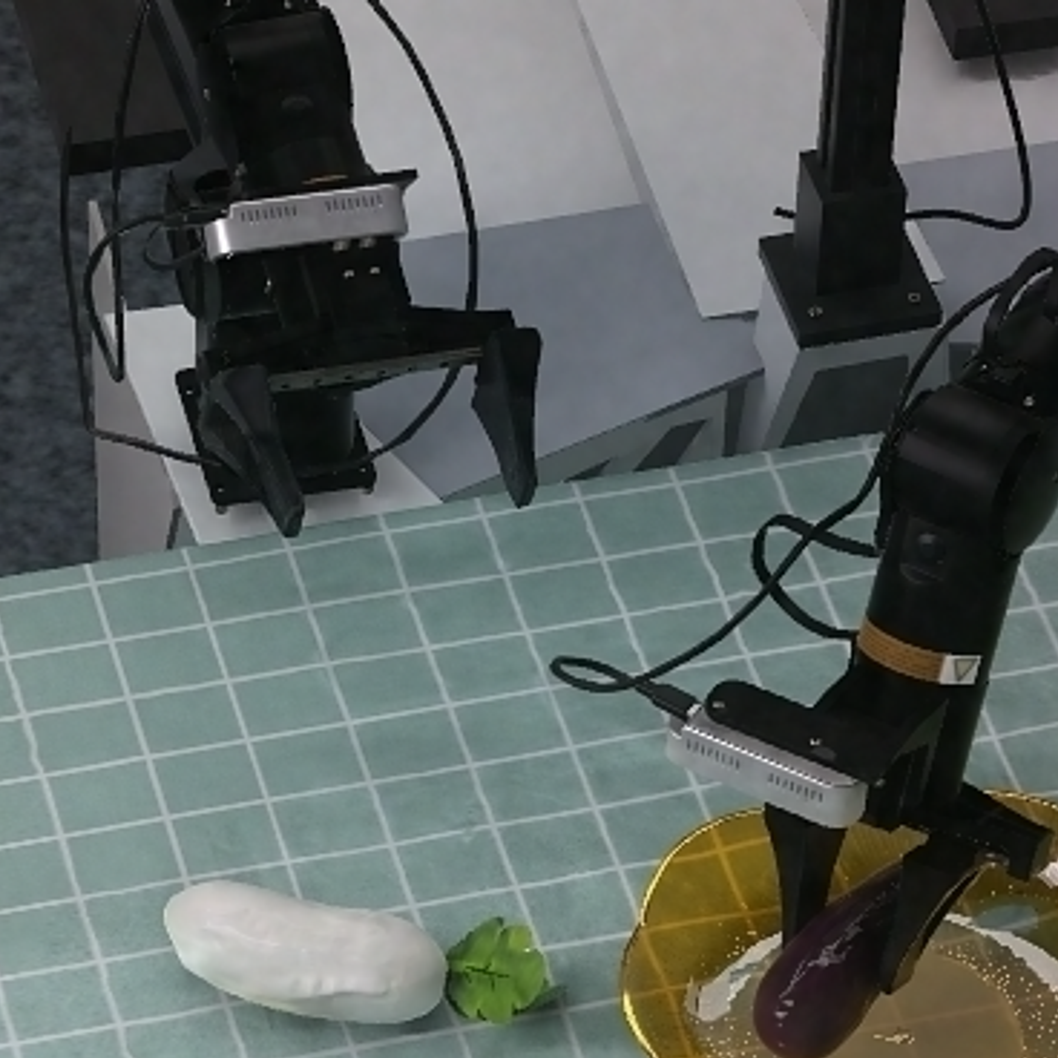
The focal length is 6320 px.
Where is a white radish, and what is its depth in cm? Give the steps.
Pixel: (208, 938)
Opposite edges: (169, 935), (565, 989)
Size in the image = √((565 − 169)² + (989 − 935)²) = 400 px
True size ≈ 17.4 cm
Distance = focal length × true size ÷ size in the image = 6320 × 17.4 ÷ 400 = 274.9 cm
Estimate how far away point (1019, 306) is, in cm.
266.8
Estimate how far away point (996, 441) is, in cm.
261.0
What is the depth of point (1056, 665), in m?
2.92
